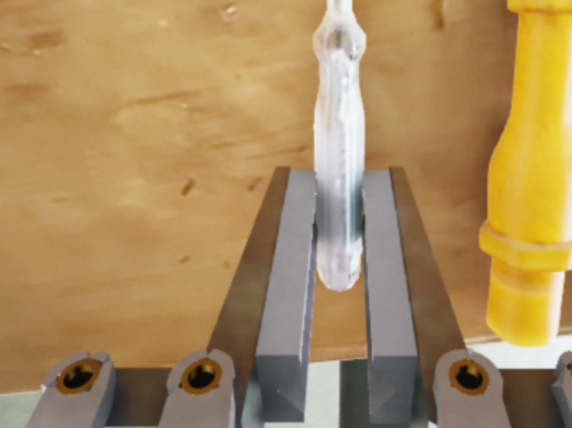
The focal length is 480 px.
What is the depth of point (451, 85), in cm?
15.9
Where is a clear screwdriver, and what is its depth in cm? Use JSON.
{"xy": [343, 144], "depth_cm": 12.7}
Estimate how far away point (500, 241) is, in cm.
15.2
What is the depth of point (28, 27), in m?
0.153
